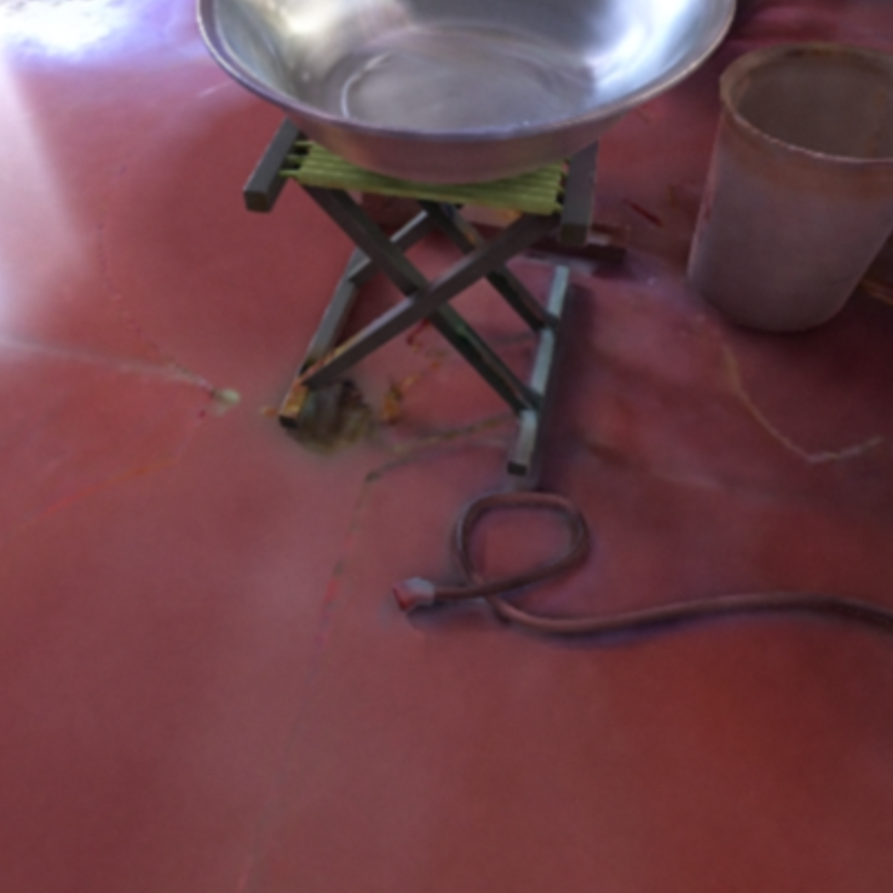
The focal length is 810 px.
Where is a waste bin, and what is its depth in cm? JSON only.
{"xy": [838, 109], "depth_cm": 84.6}
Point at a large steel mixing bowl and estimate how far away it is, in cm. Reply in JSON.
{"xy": [317, 36], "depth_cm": 68.7}
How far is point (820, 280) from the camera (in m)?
0.806
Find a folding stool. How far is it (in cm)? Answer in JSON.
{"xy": [322, 173], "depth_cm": 60.9}
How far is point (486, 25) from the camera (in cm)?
71.0
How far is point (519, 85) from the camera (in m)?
0.652
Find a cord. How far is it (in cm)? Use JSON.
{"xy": [419, 588], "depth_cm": 67.5}
